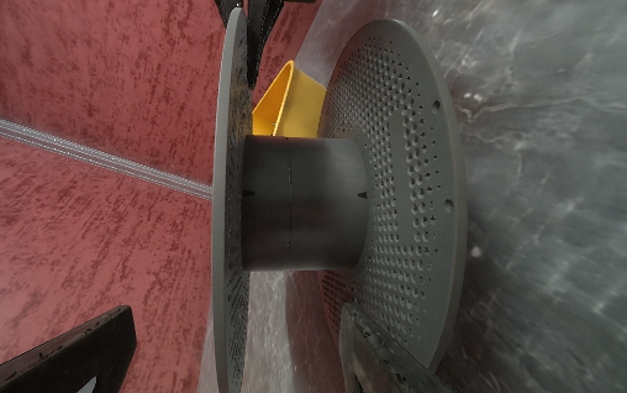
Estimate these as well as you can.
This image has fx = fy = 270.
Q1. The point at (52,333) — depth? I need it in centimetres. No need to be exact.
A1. Close to 42 centimetres.

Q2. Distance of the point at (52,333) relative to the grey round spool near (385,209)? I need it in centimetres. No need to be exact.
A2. That's roughly 61 centimetres.

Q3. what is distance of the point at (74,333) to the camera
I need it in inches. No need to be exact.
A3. About 2 inches.

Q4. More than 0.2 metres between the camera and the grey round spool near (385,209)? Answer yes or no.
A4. No.

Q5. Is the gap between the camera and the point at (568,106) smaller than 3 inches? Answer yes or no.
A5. No.

